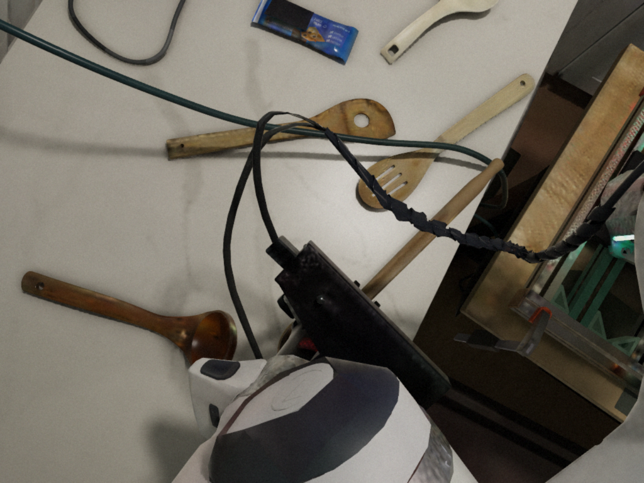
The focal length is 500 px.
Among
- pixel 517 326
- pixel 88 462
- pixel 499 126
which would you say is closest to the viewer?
pixel 88 462

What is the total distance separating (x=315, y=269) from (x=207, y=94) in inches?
15.99

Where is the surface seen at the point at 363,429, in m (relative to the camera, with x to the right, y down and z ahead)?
(0.018, 0.082, 0.217)

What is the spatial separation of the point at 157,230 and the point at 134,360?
0.530ft

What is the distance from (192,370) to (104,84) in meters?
0.441

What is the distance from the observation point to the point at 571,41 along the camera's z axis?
1405mm

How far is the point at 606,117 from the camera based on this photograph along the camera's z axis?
917 mm

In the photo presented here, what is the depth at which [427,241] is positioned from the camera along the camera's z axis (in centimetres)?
54.4

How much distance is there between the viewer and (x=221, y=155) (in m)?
0.649

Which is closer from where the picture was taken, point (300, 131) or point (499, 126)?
point (300, 131)

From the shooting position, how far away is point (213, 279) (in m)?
0.629

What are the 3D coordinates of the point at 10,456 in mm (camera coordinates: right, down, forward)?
(-365, 252, 584)

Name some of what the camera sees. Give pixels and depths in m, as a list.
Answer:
- blue packet [316,26]: 0.668 m
- wooden spoon [407,258]: 0.538 m
- dark cord [124,80]: 0.487 m
- brown wooden ladle [213,329]: 0.606 m
- cream serving spoon [414,32]: 0.670 m

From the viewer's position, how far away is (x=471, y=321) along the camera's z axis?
1586 millimetres

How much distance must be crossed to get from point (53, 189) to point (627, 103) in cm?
96.9

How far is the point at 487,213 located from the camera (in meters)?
1.189

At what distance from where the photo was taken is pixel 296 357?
1.202 feet

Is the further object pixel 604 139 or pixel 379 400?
pixel 604 139
